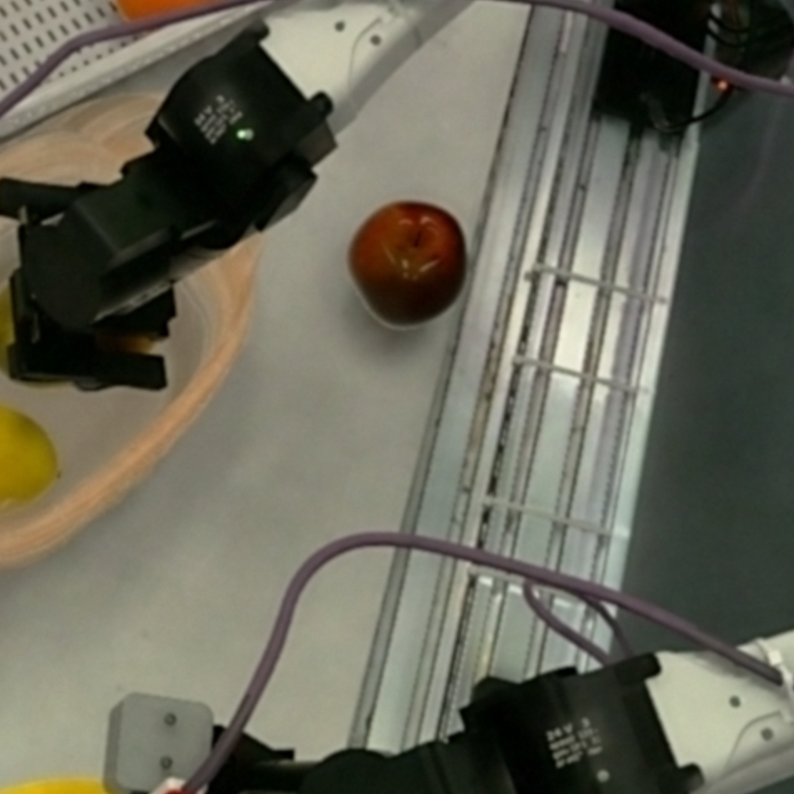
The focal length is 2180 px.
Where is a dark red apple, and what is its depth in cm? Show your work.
Pixel: (417, 249)
Opposite edges: (382, 205), (438, 318)
Size in pixels = sqrt((438 - 382)^2 + (318 - 205)^2) = 126 px
Physical size ≈ 7.9 cm
Distance from the camera = focal length * physical size / size in pixels = 2180 * 7.9 / 126 = 136.7 cm
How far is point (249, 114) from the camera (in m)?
1.108
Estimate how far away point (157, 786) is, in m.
0.944
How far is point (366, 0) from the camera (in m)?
1.115
